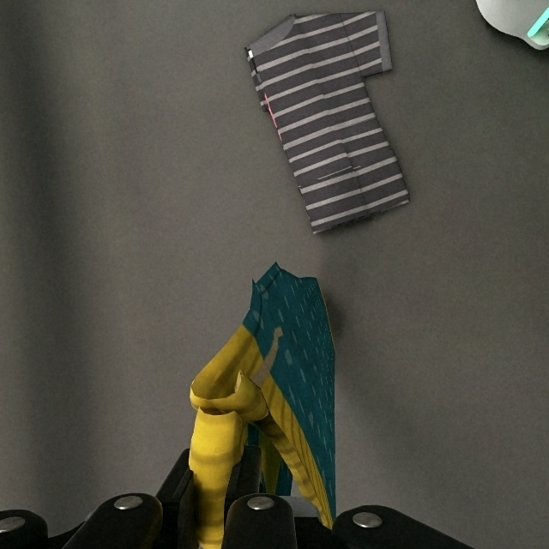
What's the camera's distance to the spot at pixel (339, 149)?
about 671 mm
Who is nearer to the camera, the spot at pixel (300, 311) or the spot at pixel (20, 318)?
the spot at pixel (300, 311)
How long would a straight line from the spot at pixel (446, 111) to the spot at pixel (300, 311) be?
about 502 mm
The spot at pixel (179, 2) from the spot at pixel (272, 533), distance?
about 863 mm
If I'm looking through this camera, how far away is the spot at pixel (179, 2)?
about 754 mm
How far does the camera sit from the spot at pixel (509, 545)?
about 632 mm
